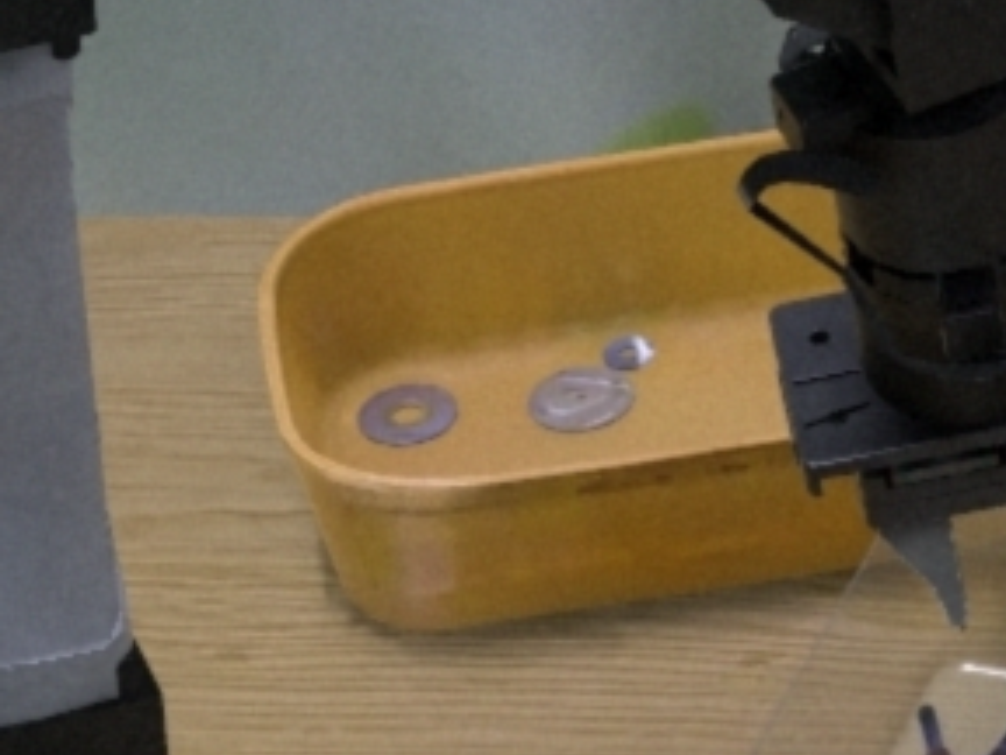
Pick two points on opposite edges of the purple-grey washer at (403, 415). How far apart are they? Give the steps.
True size ~ 3.2 cm
Edge pixels: (356, 415), (457, 415)
Apparent size = 457 - 356 = 101 px
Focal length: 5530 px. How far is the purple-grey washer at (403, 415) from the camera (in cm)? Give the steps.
Distance = focal length * true size / apparent size = 5530 * 3.2 / 101 = 175.2 cm
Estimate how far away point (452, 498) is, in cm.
162.4
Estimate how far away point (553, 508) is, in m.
1.63
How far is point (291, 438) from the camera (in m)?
1.64
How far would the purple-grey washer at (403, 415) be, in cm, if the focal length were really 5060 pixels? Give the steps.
Distance = focal length * true size / apparent size = 5060 * 3.2 / 101 = 160.3 cm
